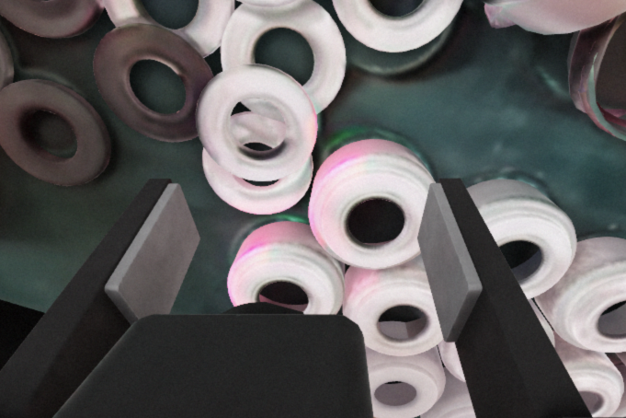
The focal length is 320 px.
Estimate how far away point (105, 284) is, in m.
0.071
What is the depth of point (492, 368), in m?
0.067
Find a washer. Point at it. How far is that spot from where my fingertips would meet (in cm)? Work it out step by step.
Where the fingertips would meet: at (306, 213), depth: about 10.8 cm
Washer: at (239, 156), depth: about 16.1 cm
Forward = object depth - fingertip depth = 16.1 - 10.8 = 5.3 cm
Right of the fingertips: about -3.8 cm
Down from the fingertips: about -2.0 cm
Distance = sqrt(forward^2 + right^2 + down^2) = sqrt(5.3^2 + (-3.8)^2 + (-2.0)^2) = 6.8 cm
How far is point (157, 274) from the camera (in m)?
0.087
